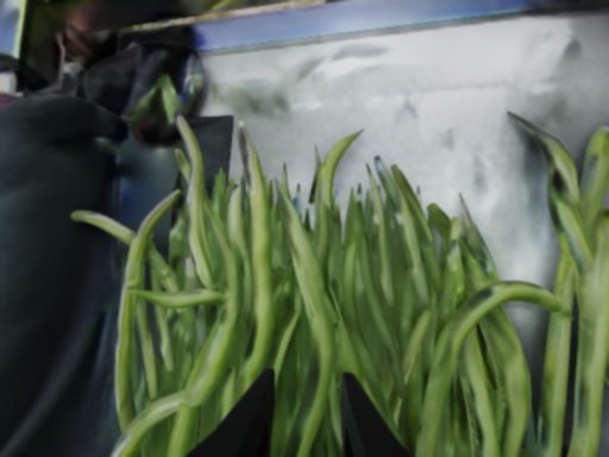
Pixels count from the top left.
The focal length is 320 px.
In camera coordinates, the spot at pixel (77, 261) has a depth of 0.18 metres.
Seen from the camera, the loose green bean at (295, 445) lies at a depth of 0.12 metres.
The image puts the spot at pixel (24, 27) at a depth of 0.18 metres.
From the lens, the spot at pixel (534, 286) is about 0.14 metres away.
